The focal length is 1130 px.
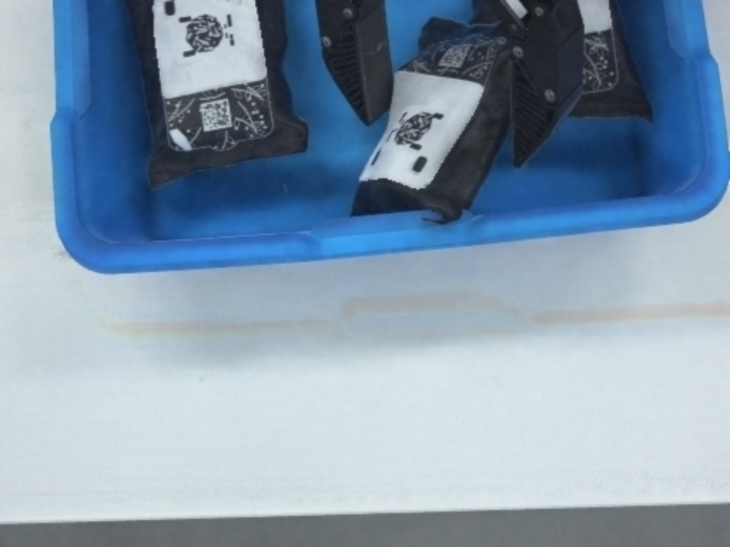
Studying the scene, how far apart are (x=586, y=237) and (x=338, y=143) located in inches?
5.63

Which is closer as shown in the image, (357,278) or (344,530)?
(357,278)

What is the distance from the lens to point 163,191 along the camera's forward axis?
24.27 inches

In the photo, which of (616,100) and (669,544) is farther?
(669,544)

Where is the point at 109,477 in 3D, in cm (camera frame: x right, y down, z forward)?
(-13.3, 10.7, 58.9)

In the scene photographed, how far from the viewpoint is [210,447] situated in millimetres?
589

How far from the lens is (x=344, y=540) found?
1.312 metres

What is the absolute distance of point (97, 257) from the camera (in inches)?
20.91

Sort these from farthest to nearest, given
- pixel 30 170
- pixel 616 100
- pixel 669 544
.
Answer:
pixel 669 544, pixel 30 170, pixel 616 100

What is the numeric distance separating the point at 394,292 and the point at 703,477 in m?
0.184

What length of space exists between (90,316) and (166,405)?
0.210ft

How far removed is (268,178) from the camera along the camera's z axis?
2.017ft

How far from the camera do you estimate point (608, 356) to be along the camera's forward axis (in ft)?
1.928

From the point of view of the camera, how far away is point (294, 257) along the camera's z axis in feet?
1.735

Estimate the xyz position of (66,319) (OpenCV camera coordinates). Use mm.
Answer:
(-161, 25, 607)

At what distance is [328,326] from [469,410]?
8.6 centimetres

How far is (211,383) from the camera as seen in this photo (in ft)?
1.955
